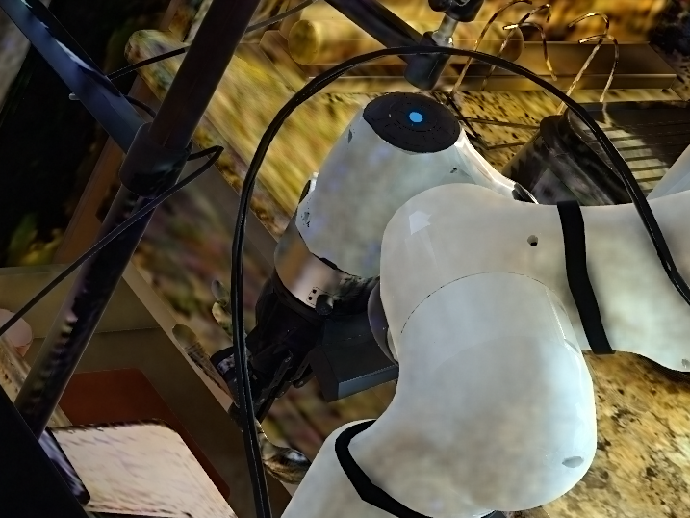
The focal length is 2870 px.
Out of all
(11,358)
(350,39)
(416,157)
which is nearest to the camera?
(416,157)

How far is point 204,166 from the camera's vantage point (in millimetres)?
1964

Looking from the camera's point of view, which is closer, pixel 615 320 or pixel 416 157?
pixel 615 320

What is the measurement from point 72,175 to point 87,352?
0.548ft

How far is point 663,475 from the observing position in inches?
92.39

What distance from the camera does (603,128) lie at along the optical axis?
2.599 metres

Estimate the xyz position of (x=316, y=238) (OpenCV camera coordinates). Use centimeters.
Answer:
(-2.2, -1.5, 214.4)

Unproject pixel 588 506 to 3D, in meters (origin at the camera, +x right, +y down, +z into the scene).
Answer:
(0.192, 0.195, 2.263)

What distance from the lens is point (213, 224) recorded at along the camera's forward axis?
254.0 cm

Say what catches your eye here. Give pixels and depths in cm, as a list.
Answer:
- wire rack [461, 116]: 266.6 cm

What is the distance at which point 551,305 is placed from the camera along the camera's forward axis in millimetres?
1766

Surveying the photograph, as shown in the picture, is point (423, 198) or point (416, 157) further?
point (416, 157)

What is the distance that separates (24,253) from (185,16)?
0.304 meters

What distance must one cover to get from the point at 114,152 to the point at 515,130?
0.381 metres

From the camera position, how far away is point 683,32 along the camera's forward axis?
292.5cm

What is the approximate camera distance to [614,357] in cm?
246.4

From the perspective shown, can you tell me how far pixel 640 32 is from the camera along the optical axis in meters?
2.930

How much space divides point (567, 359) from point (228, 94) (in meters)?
0.882
